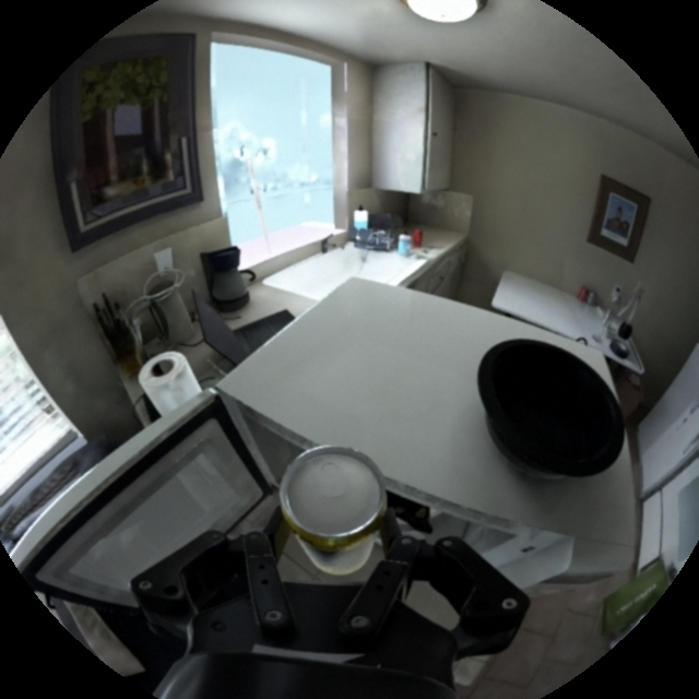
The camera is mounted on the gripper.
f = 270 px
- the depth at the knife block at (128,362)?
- 71.5 cm
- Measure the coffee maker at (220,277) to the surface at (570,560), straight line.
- 118.2 cm
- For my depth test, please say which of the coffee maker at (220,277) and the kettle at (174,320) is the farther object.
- the coffee maker
